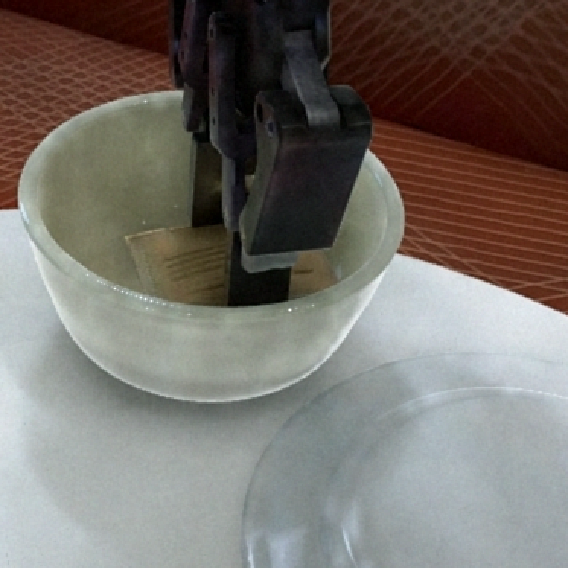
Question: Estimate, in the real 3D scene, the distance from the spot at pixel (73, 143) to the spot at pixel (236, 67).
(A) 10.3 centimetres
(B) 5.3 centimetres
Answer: (A)

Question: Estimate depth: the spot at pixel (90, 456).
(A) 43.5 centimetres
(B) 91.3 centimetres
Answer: (A)

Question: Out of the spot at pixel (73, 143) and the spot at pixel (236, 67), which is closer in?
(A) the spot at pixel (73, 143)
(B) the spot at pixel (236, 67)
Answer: (B)

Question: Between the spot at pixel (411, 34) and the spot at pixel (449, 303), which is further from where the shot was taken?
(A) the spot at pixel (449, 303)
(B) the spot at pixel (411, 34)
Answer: (B)

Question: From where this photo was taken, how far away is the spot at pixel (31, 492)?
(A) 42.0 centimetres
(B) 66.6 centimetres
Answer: (A)

